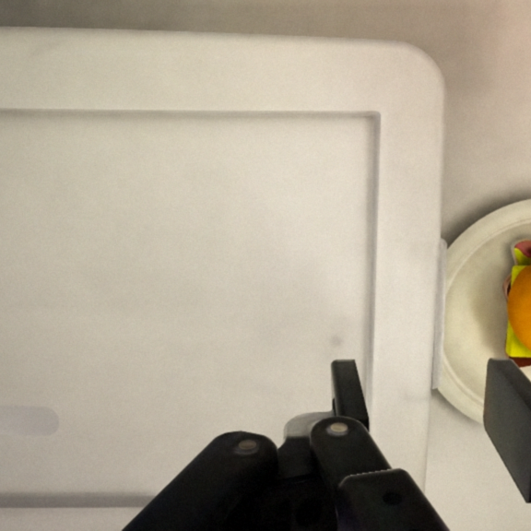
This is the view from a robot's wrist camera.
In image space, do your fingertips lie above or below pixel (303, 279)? Below.
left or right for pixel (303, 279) Left.
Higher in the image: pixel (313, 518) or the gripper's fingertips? The gripper's fingertips.
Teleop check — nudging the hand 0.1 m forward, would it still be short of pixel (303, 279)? Nope.
